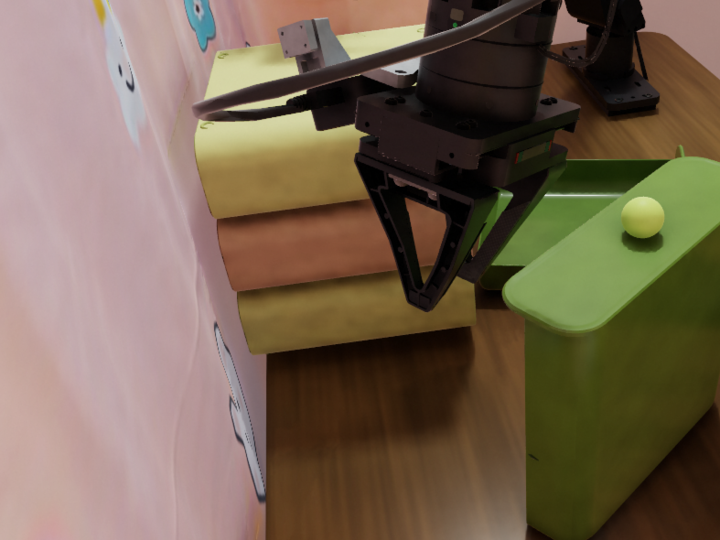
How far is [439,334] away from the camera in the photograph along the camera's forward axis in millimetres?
699

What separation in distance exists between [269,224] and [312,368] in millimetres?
150

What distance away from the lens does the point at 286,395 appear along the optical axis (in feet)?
2.176

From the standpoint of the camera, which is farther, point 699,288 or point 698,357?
point 698,357

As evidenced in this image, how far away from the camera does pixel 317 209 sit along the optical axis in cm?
60.4

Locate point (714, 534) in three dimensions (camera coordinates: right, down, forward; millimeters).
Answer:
(235, 175, 507)

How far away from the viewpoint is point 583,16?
3.229 ft

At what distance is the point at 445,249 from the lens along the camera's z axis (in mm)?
360

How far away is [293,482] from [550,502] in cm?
19.7

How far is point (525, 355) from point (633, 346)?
0.062 meters

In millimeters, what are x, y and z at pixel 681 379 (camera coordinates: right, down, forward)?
(215, 73, 513)

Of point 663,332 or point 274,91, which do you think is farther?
point 663,332

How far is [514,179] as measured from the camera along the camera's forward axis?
13.57 inches

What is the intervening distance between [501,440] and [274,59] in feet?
1.205

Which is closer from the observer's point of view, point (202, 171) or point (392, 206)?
point (392, 206)

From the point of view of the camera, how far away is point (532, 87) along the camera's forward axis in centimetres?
33.6

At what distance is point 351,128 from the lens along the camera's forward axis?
0.556 meters
